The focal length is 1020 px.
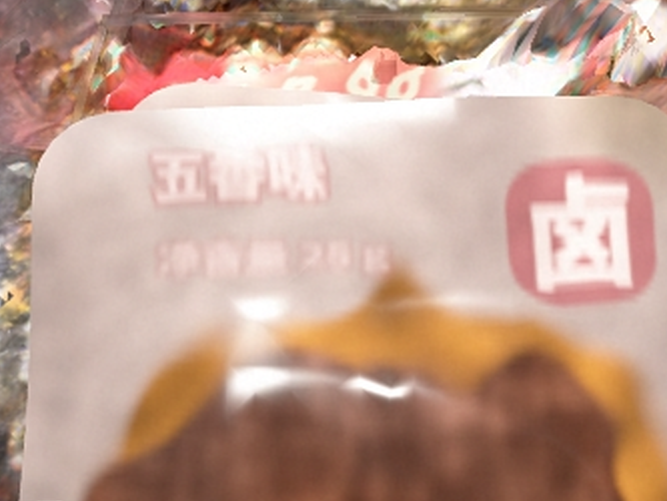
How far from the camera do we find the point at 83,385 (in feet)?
0.38

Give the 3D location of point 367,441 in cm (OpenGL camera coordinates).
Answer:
(0.4, -2.0, -10.8)

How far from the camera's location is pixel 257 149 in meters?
0.12

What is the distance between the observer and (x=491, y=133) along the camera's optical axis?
11.6 cm

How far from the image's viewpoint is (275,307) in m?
0.11

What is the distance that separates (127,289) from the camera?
0.12m

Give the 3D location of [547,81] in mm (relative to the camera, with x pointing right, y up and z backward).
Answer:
(66, 52, -309)

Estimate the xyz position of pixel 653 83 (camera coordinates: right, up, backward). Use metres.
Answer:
(0.087, 0.045, -0.268)

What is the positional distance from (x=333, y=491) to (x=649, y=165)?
0.168 ft

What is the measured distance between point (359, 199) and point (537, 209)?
0.067 ft

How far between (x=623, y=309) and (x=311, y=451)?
0.124 feet

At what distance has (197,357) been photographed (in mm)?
112

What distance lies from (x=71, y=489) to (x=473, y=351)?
0.04m

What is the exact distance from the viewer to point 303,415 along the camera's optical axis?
0.11 metres

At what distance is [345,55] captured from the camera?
13.21 inches

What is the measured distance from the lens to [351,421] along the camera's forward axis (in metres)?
0.11
